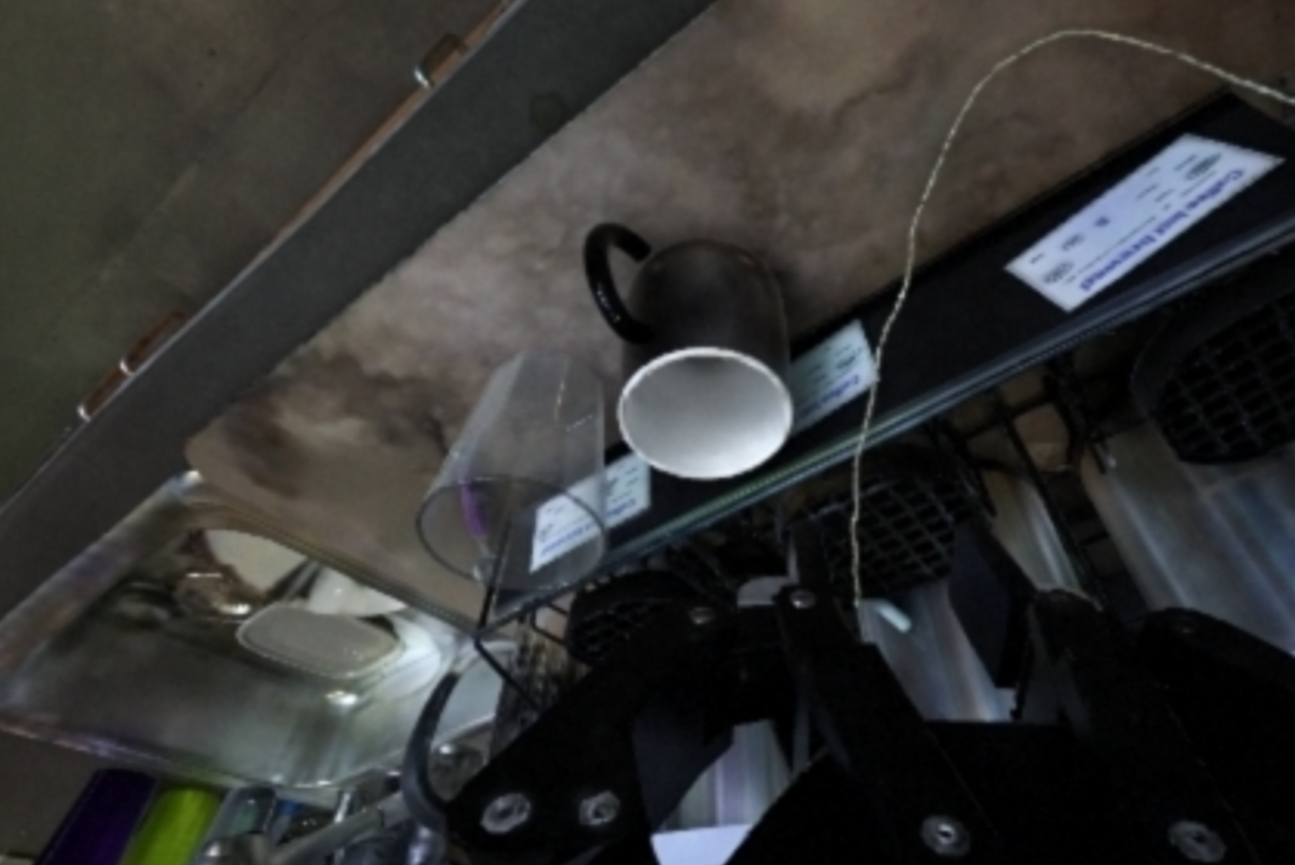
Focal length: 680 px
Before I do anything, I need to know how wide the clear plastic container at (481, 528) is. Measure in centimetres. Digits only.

7.8

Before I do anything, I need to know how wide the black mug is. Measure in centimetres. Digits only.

8.5

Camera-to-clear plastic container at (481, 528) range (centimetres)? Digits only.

38.3

